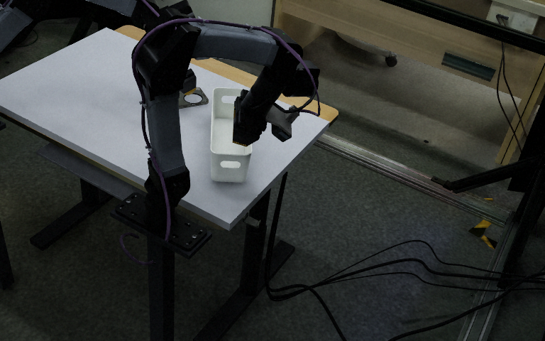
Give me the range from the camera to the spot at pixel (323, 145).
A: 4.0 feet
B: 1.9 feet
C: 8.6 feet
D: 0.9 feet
C
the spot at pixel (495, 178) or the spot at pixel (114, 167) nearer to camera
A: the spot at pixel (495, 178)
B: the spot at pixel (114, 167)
B
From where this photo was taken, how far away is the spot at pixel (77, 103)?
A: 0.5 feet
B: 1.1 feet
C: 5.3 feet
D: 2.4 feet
C
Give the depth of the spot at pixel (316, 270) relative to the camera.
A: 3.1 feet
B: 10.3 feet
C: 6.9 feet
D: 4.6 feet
C
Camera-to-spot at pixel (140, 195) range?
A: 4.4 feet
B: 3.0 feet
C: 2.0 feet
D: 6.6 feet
A
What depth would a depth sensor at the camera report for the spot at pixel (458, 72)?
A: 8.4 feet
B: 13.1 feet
A
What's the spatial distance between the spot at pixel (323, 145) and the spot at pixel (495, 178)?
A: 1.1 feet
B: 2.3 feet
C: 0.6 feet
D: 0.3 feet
B
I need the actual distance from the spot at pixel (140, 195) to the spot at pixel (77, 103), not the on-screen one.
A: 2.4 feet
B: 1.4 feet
B
